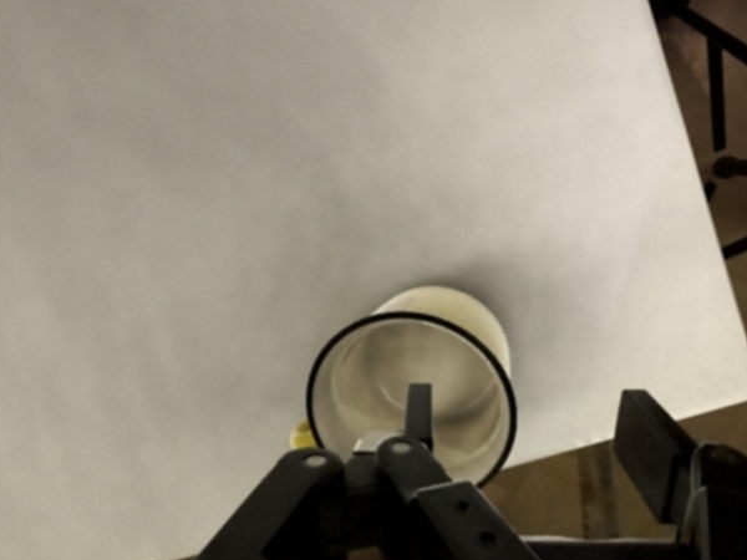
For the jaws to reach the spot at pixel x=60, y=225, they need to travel 263 millimetres to the left, 31 millimetres up and 194 millimetres forward.
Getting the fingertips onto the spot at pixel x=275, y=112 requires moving 114 millimetres to the left, 95 millimetres up and 171 millimetres forward.
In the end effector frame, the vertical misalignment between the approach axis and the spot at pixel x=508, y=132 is 84 millimetres up.
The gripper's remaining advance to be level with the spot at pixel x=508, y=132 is 150 millimetres.
